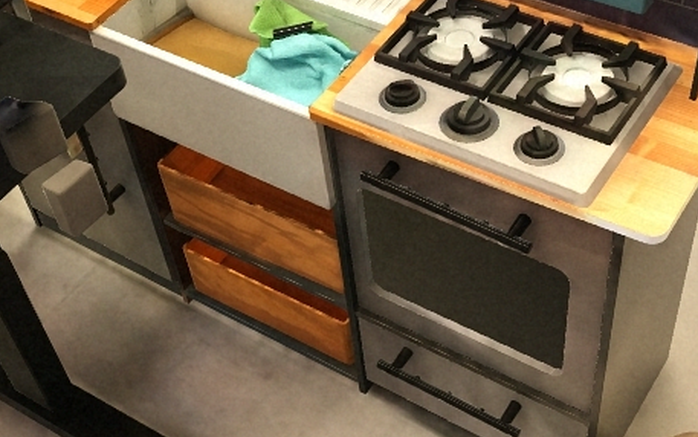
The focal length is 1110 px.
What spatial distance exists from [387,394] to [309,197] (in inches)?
16.71

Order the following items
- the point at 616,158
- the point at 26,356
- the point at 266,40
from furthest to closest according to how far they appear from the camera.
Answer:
the point at 26,356 > the point at 266,40 > the point at 616,158

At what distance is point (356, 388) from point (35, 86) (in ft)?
2.486

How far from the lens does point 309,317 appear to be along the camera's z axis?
1581 millimetres

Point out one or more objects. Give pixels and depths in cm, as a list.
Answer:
- stove knob (394, 93): 116.4 cm
- oven drawer (486, 398): 143.8 cm

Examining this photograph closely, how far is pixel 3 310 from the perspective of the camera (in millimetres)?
1425

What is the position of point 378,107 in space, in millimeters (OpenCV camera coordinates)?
(31, -117, 1171)

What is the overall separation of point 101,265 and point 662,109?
1028 mm

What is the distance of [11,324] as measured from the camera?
1448 mm

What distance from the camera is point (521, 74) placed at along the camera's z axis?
1.185m

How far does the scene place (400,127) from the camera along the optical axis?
1153mm

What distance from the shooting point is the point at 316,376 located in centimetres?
165.4

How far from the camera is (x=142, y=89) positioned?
54.14 inches

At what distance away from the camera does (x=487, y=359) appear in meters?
1.386

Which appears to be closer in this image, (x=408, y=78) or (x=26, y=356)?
(x=408, y=78)

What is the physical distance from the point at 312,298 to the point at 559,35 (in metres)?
0.645

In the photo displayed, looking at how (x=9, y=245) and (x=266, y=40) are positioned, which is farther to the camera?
(x=9, y=245)

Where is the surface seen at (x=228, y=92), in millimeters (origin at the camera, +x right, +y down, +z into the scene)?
(-138, -144, 1270)
